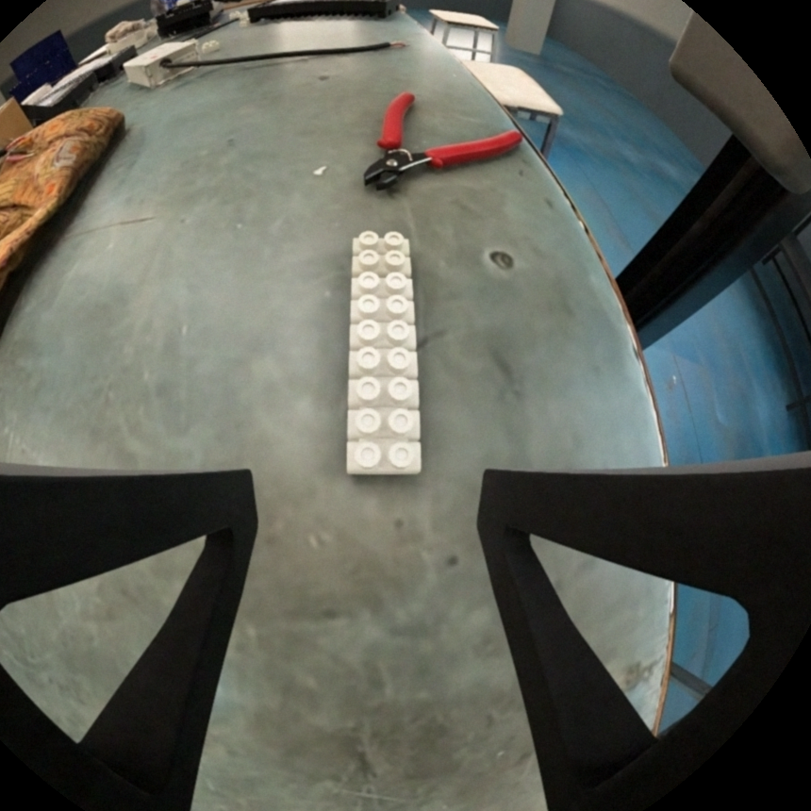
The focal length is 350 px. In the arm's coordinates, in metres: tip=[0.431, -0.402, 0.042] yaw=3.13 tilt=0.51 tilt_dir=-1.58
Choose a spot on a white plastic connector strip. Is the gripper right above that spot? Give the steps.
White plastic connector strip: at (372, 418)
Spot straight below the gripper: (366, 502)
Error right in the image ≈ 0.002 m
Error up in the image ≈ 0.027 m
Image right, in the arm's axes = (cos(yaw), sin(yaw)) = (cos(3.13), sin(3.13)) = (-1.000, 0.012)
Image up, in the arm's axes = (-sin(yaw), cos(yaw)) = (-0.012, -1.000)
Move = error right · image right + error up · image up = 0.002 · (-1.000, 0.012) + 0.027 · (-0.012, -1.000) = (-0.002, -0.027) m
New position = tip + move = (0.431, -0.402) + (-0.002, -0.027) = (0.429, -0.429) m
Distance to move = √((-0.002)² + (-0.027)²) = 0.027 m
Lined up (within 0.02 m)? 0.027 ≥ 0.02, so no
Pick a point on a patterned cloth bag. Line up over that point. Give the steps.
Patterned cloth bag: at (34, 201)
Spot straight below the gripper: (366, 502)
Error right in the image ≈ -0.259 m
Error up in the image ≈ 0.188 m
Image right, in the arm's axes = (cos(yaw), sin(yaw)) = (cos(3.13), sin(3.13)) = (-1.000, 0.012)
Image up, in the arm's axes = (-sin(yaw), cos(yaw)) = (-0.012, -1.000)
Move = error right · image right + error up · image up = -0.259 · (-1.000, 0.012) + 0.188 · (-0.012, -1.000) = (0.257, -0.191) m
New position = tip + move = (0.431, -0.402) + (0.257, -0.191) = (0.688, -0.593) m
Distance to move = √(0.257² + (-0.191)²) = 0.320 m
Lined up before moving (within 0.02 m)? 0.320 ≥ 0.02, so no
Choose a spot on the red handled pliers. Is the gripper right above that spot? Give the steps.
Red handled pliers: at (393, 124)
Spot straight below the gripper: (366, 502)
Error right in the image ≈ 0.017 m
Error up in the image ≈ 0.214 m
Image right, in the arm's axes = (cos(yaw), sin(yaw)) = (cos(3.13), sin(3.13)) = (-1.000, 0.012)
Image up, in the arm's axes = (-sin(yaw), cos(yaw)) = (-0.012, -1.000)
Move = error right · image right + error up · image up = 0.017 · (-1.000, 0.012) + 0.214 · (-0.012, -1.000) = (-0.020, -0.214) m
New position = tip + move = (0.431, -0.402) + (-0.020, -0.214) = (0.411, -0.616) m
Distance to move = √((-0.020)² + (-0.214)²) = 0.215 m
Lined up (within 0.02 m)? 0.215 ≥ 0.02, so no
